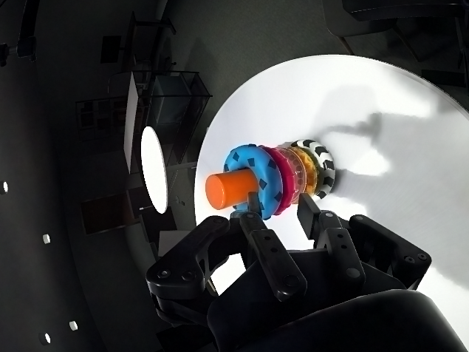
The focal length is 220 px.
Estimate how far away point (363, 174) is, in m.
0.282
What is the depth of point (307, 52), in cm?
136.9
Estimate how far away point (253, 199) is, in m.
0.151
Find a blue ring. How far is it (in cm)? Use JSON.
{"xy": [239, 157], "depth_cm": 25.6}
